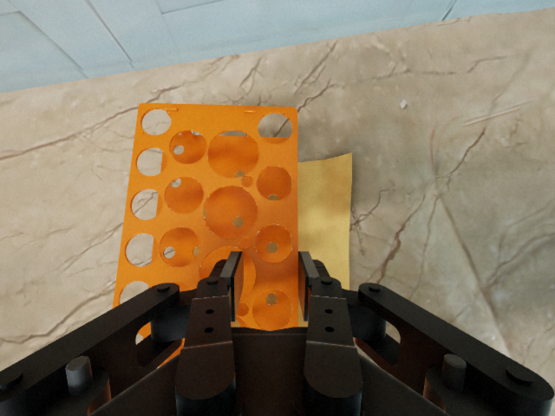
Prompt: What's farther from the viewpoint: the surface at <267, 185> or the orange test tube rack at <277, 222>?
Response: Of the two, the surface at <267, 185> and the orange test tube rack at <277, 222>, the farther is the surface at <267, 185>.

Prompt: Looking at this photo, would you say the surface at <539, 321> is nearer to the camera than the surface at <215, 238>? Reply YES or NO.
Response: NO

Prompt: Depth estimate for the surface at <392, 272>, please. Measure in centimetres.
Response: In camera coordinates, the surface at <392, 272> has a depth of 23.8 cm.

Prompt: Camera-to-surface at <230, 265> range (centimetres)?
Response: In camera coordinates, the surface at <230, 265> has a depth of 13.1 cm.

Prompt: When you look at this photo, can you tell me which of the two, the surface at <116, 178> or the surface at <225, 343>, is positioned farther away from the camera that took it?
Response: As for the surface at <116, 178> and the surface at <225, 343>, the farther away is the surface at <116, 178>.

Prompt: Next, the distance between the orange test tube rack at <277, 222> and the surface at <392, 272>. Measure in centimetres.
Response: The estimated distance from the surface at <392, 272> to the orange test tube rack at <277, 222> is 14.3 cm.

